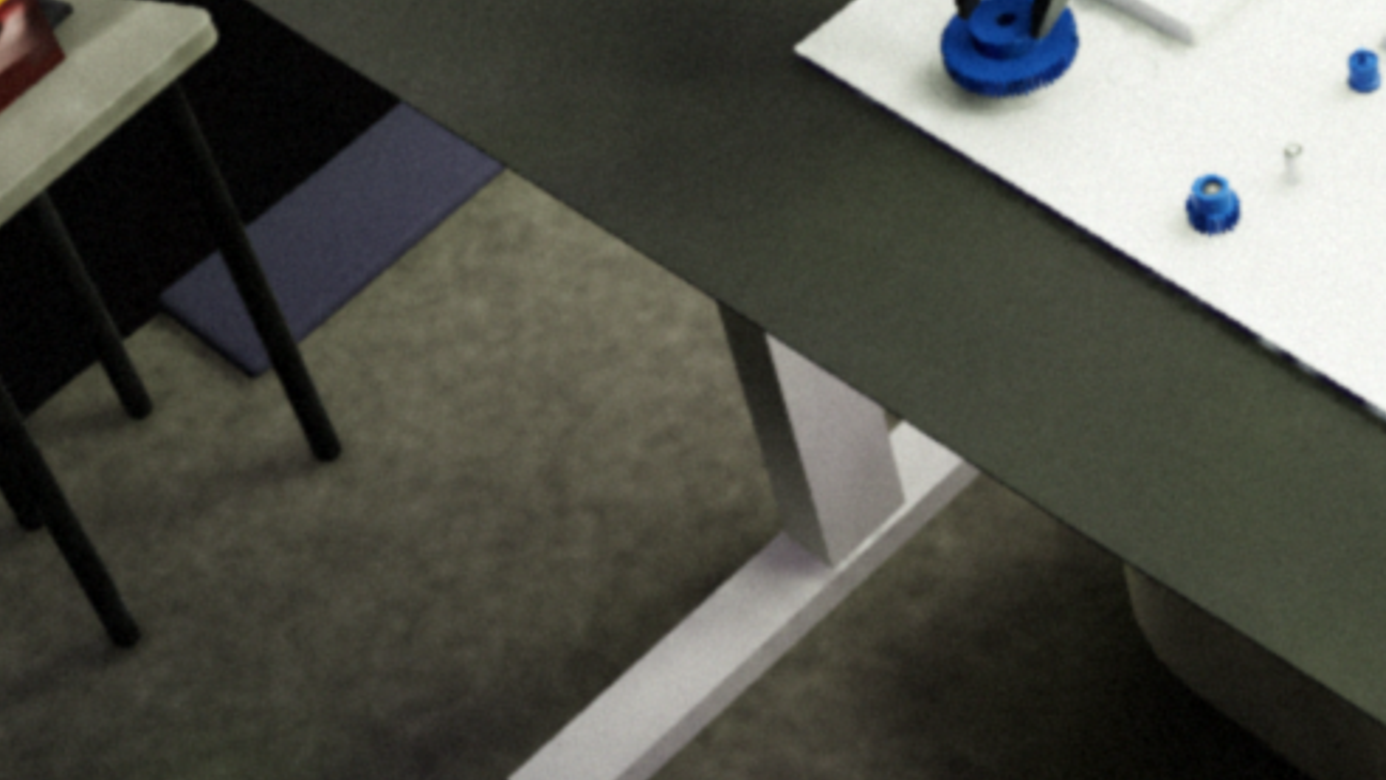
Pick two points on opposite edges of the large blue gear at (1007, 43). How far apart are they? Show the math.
True size: about 6.3 cm
Edges: (940, 43), (1078, 43)
Apparent size = 1078 - 940 = 138 px
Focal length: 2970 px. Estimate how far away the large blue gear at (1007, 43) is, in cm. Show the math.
Distance from the camera = focal length * true size / apparent size = 2970 * 6.3 / 138 = 135.6 cm
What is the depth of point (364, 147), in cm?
274.8
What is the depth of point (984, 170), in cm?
136.2
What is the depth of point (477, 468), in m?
2.468
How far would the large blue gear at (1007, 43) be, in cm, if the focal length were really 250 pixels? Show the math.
Distance from the camera = focal length * true size / apparent size = 250 * 6.3 / 138 = 11.4 cm
